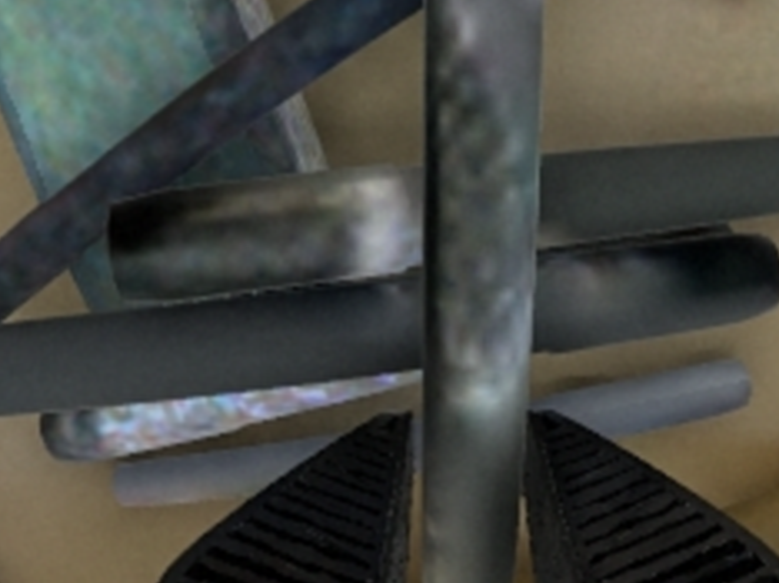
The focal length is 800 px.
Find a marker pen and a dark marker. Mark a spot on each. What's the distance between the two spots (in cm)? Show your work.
Marker pen: pixel (224, 358), depth ≈ 11.1 cm
Dark marker: pixel (334, 221), depth ≈ 10.7 cm
Gap in the image plane ≈ 2.5 cm
Depth gap = 11.1 - 10.7 = 0.4 cm
Total distance = sqrt(gap in the image plane^2 + depth gap^2) = sqrt(2.5^2 + 0.4^2) = 2.5 cm
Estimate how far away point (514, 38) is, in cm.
8.9
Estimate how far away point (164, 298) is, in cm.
10.4
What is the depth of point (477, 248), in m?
0.096
